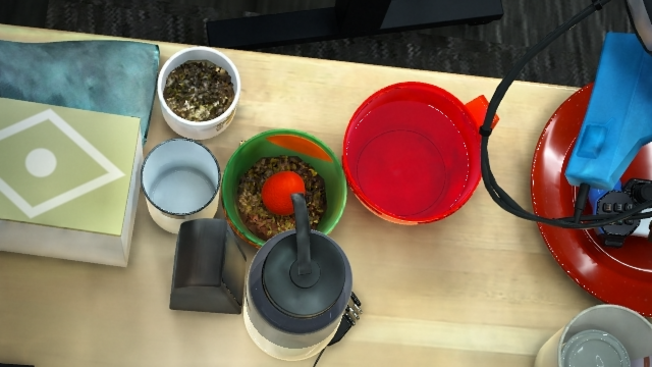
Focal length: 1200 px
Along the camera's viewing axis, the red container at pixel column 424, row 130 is 47 inches out.
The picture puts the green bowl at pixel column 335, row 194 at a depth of 46 inches.
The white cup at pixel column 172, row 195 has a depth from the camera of 47 inches.
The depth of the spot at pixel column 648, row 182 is 47 inches.
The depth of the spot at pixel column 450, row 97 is 46 inches.
